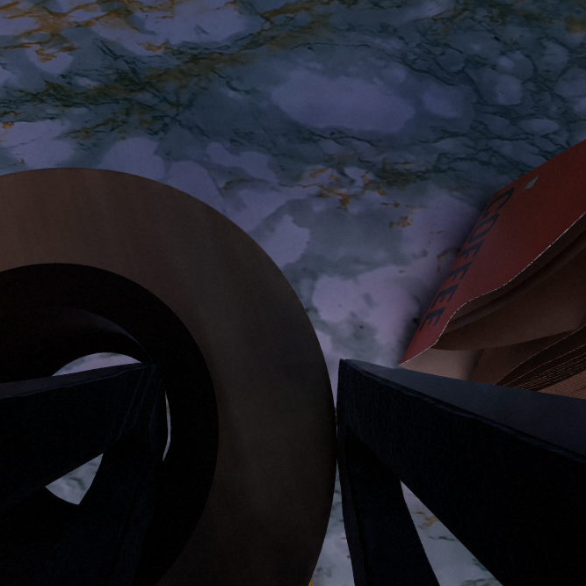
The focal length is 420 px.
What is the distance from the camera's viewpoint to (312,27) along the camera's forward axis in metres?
0.262

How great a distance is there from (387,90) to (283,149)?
0.075 m

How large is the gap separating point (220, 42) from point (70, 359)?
0.233 metres

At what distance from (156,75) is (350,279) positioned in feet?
0.551

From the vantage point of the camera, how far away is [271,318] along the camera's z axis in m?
0.074

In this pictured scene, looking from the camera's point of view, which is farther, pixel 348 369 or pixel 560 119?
pixel 560 119

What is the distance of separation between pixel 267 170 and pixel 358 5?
0.127 metres

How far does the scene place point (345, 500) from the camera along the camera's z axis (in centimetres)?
6.6

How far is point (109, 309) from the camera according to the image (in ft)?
0.239

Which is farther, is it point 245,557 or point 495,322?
point 495,322

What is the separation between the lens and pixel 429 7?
271 mm

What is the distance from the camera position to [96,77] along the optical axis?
245mm

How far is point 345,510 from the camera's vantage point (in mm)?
65

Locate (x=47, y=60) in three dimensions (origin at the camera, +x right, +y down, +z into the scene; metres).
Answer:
(-0.146, -0.139, 0.245)

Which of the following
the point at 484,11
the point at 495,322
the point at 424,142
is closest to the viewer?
the point at 495,322

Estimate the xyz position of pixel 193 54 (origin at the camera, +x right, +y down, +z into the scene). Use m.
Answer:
(-0.060, -0.145, 0.253)

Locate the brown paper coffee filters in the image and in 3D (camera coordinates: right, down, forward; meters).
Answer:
(534, 321), at (0.098, 0.012, 0.173)

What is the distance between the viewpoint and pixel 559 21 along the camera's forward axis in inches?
10.85
